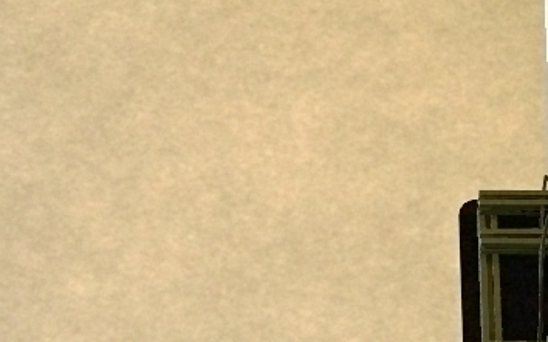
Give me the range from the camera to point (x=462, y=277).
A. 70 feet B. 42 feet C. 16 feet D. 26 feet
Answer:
C
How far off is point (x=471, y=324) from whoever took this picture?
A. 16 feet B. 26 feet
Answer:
A
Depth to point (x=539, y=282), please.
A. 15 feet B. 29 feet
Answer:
A
